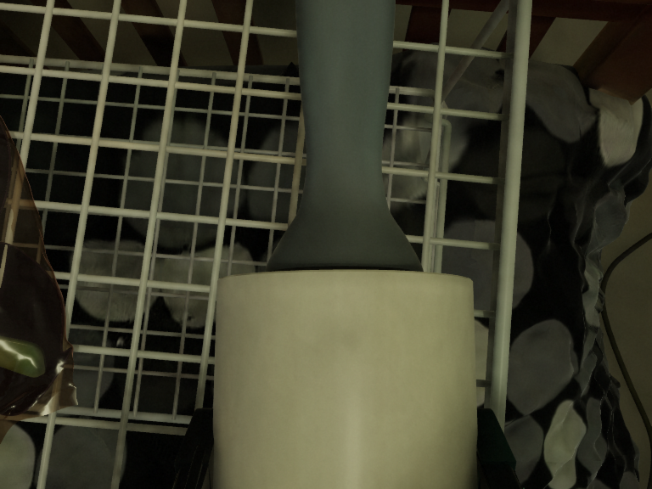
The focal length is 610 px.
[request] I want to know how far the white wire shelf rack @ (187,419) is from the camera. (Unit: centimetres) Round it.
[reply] About 41 cm.
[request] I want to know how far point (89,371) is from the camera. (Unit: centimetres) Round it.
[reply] About 56 cm.
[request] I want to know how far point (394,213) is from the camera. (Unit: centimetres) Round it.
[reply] About 60 cm.
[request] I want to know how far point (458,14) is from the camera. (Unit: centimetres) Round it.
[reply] About 152 cm.
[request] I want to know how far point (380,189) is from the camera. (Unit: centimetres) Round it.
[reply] About 15 cm.
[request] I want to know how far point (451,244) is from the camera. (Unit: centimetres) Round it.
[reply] About 24 cm.
